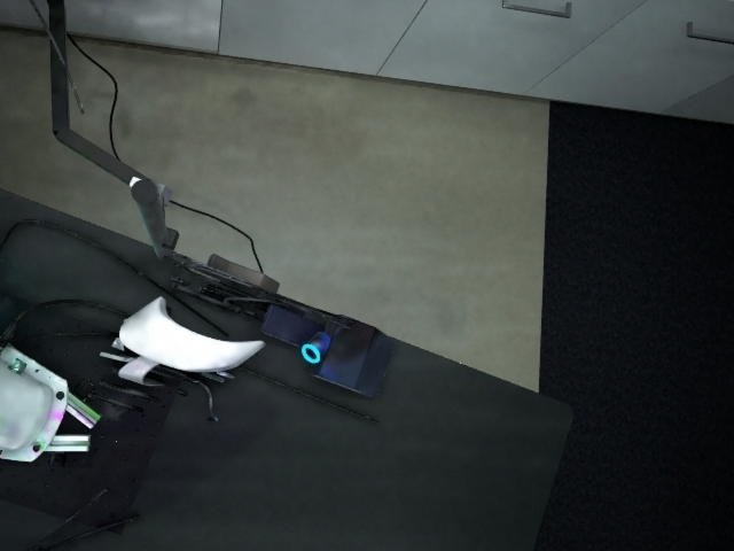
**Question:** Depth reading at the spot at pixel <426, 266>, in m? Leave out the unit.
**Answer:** 2.48

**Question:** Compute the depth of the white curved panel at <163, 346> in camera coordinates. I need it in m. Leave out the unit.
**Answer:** 1.22

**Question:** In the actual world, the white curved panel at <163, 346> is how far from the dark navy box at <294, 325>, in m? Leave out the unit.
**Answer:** 0.23

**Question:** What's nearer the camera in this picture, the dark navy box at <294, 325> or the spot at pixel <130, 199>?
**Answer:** dark navy box at <294, 325>

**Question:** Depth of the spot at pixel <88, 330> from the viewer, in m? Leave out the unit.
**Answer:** 1.34

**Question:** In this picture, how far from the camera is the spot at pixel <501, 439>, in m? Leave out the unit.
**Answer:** 1.48

